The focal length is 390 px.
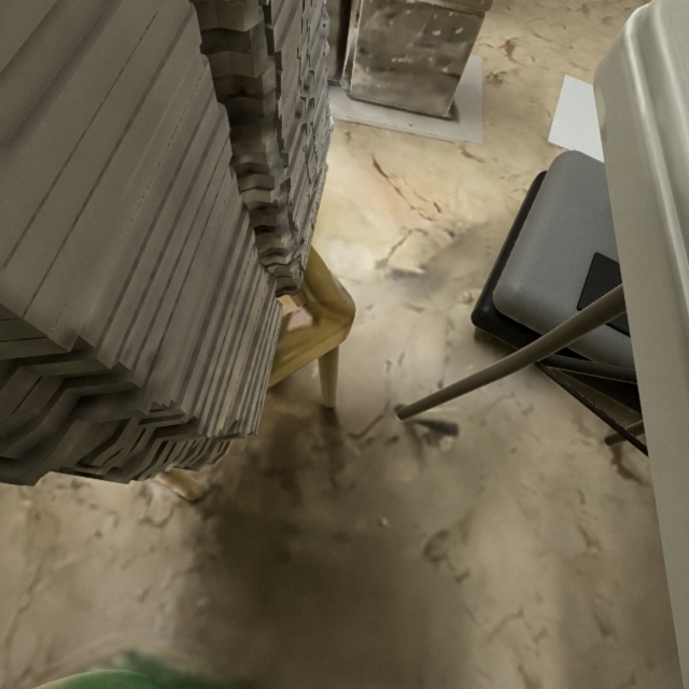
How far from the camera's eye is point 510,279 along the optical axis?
2.478 ft

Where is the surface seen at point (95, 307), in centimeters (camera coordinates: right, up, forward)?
(-7.5, 1.1, 11.9)

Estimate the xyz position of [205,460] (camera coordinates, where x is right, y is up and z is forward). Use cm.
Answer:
(-11.0, -9.1, 31.0)

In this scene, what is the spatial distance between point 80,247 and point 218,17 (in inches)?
5.07

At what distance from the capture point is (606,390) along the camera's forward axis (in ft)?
2.65

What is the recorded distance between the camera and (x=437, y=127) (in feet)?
3.74

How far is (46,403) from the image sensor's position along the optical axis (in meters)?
0.14

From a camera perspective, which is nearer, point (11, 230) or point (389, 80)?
point (11, 230)

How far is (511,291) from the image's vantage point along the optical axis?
74.5 cm

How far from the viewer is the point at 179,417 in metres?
0.20

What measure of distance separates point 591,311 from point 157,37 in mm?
415

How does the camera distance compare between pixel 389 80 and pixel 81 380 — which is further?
pixel 389 80

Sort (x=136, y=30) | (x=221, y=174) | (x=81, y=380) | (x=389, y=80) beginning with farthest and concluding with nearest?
(x=389, y=80)
(x=221, y=174)
(x=81, y=380)
(x=136, y=30)

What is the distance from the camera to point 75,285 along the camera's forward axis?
0.354ft

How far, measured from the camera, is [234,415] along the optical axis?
0.29 m

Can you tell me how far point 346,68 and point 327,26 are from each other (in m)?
1.04

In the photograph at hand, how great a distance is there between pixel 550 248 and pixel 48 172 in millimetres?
849
